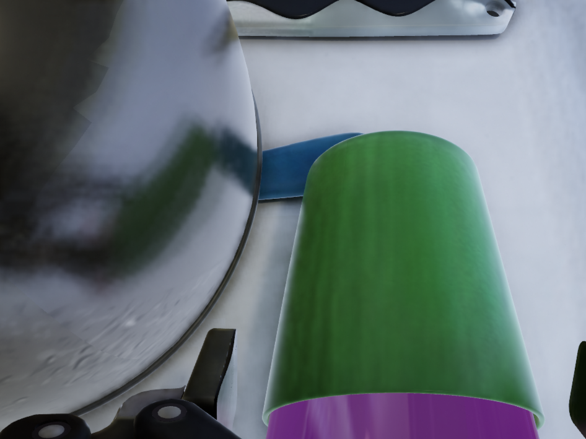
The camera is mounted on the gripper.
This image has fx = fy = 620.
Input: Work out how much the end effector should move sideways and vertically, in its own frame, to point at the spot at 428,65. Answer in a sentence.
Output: It's 2.8cm right and 7.6cm up.
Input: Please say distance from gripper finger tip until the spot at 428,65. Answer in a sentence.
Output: I estimate 14.5cm.
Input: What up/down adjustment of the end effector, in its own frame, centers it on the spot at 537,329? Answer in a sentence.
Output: You'd move 1.8cm down.
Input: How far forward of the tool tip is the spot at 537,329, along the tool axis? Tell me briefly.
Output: Around 5.4cm forward.
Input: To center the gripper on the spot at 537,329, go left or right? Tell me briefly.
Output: Right.
